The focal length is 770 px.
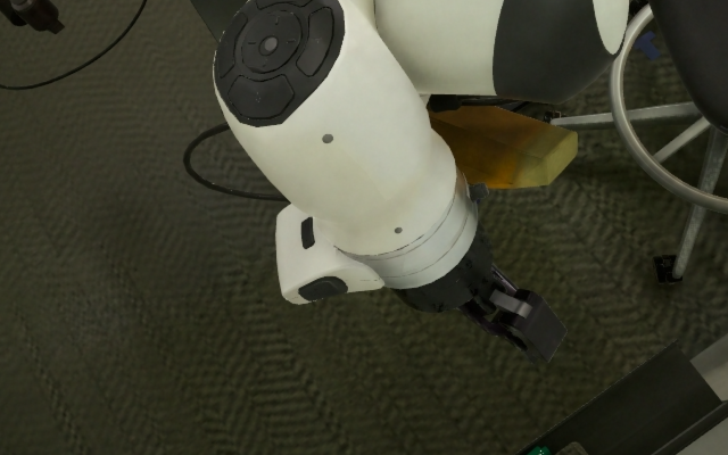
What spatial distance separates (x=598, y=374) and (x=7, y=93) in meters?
1.59

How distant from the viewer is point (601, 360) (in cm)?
159.1

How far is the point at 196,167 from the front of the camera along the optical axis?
184.9 centimetres

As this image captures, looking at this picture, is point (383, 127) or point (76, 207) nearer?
point (383, 127)

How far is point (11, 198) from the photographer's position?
6.238 feet

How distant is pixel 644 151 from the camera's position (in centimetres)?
142.7

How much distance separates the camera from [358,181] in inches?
14.48

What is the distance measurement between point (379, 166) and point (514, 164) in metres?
0.14

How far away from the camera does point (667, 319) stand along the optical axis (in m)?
1.59

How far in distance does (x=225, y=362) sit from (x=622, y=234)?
0.91 meters

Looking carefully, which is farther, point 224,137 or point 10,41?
point 10,41

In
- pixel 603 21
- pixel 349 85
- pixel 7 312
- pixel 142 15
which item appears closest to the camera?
pixel 349 85

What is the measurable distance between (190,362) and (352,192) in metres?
1.44

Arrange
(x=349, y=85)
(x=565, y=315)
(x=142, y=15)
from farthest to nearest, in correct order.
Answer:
(x=142, y=15) → (x=565, y=315) → (x=349, y=85)

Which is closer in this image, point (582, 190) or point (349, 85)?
point (349, 85)

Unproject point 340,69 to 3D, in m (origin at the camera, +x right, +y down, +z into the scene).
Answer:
(-0.010, -0.068, 0.331)

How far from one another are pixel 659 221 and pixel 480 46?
140.6 cm

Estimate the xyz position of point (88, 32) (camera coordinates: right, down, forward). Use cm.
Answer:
(-71.1, -50.3, 199.8)

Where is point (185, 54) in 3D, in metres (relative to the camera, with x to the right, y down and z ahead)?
(-0.446, -0.435, 1.938)

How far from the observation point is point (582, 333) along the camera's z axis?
63.42 inches

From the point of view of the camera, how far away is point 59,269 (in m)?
1.83

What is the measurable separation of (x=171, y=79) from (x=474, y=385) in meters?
1.05

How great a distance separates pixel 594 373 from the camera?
1.59m
